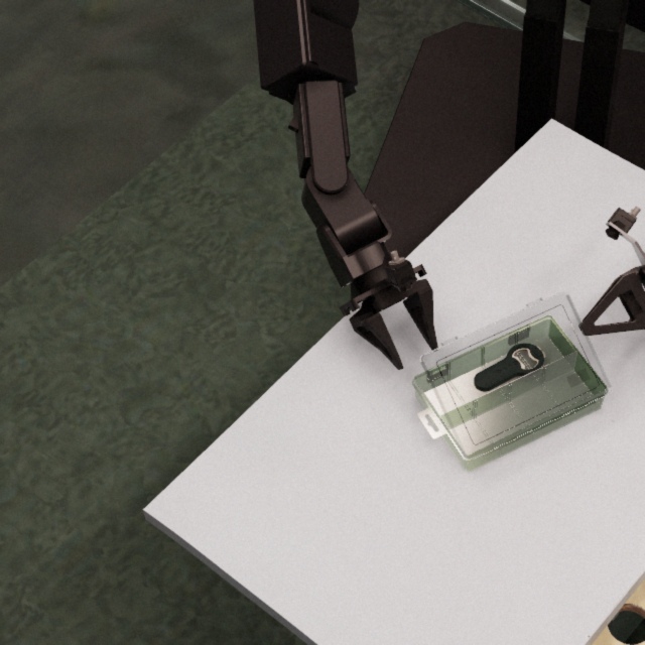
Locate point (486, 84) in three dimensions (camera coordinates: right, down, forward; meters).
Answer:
(0.289, -0.421, 2.729)

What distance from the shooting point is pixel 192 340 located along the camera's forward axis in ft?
8.97

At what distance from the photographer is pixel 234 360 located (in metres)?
2.70

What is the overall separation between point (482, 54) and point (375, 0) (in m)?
0.54

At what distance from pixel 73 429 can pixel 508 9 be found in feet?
4.19

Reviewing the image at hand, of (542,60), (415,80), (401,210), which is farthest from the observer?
(415,80)

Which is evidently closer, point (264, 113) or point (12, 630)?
point (12, 630)

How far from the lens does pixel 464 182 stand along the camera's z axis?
259.4 centimetres

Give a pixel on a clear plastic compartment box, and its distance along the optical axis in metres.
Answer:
[478, 416], 1.774 metres

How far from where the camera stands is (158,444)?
2605mm

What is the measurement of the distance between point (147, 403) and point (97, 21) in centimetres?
98.5

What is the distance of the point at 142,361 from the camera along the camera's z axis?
106.73 inches

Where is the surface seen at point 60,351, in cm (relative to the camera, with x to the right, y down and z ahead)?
(-46.3, 5.1, 273.3)

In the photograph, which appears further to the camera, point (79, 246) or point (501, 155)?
point (79, 246)

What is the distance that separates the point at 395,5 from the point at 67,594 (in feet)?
4.77

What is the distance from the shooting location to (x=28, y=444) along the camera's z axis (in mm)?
2618

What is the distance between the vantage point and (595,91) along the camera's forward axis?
2396mm

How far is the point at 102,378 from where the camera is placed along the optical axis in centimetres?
269.3
